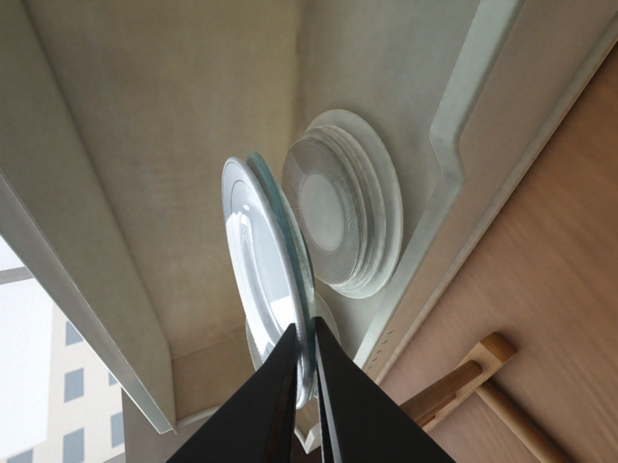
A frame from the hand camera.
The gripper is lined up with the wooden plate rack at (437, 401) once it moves 76 mm to the right and 64 mm down.
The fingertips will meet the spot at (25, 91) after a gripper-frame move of 181 mm to the left, 107 mm up and 96 mm forward.
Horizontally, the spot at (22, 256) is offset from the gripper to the left.
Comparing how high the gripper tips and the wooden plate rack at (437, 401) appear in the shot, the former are higher.
